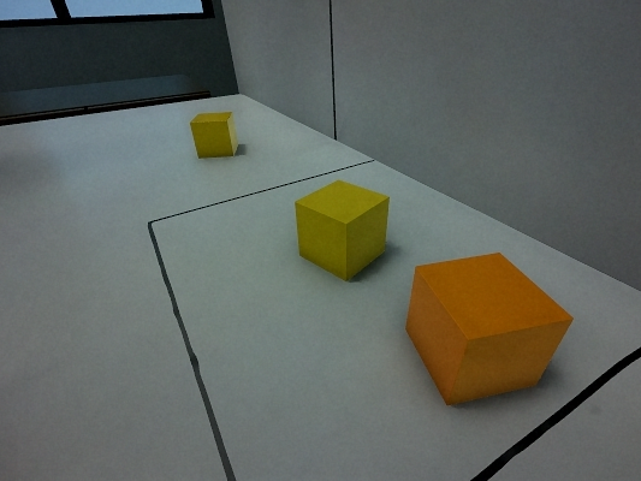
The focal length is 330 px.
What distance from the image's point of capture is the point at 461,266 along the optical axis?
0.459 feet

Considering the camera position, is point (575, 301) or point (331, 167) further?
point (331, 167)

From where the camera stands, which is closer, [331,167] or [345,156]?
[331,167]

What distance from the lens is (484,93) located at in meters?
0.221

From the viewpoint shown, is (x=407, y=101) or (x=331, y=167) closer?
(x=407, y=101)

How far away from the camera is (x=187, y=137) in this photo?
448 mm

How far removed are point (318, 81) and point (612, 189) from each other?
0.325 meters

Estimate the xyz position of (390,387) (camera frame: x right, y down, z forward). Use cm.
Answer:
(2.9, 6.2, 13.9)

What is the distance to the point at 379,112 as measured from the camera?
32.3 cm

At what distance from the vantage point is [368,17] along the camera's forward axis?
0.293 metres

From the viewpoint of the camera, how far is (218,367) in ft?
0.490

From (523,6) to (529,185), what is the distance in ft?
0.333

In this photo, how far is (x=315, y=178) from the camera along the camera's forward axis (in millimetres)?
319

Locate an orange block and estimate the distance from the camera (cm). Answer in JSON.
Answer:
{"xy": [473, 336], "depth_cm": 11.0}

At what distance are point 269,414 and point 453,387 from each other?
0.072 metres

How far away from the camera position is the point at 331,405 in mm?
133

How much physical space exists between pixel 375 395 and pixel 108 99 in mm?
1164

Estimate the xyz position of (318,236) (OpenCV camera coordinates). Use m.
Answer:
(-0.001, -0.002, 0.193)

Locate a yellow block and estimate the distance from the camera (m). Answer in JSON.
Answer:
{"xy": [217, 135], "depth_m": 0.364}
